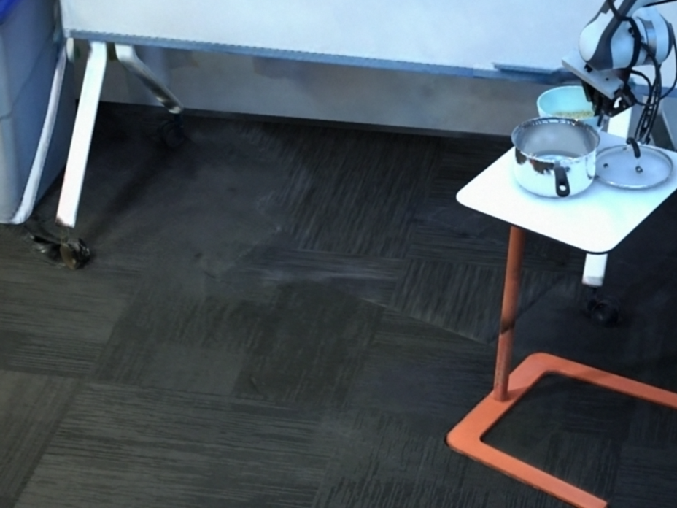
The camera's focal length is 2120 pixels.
the silver pot at (569,159), width 0.5 feet.
Give me the range from the camera to the glass pot lid at (647,169). 14.0 feet.
the depth at the silver pot at (569,159)? 13.6 feet.
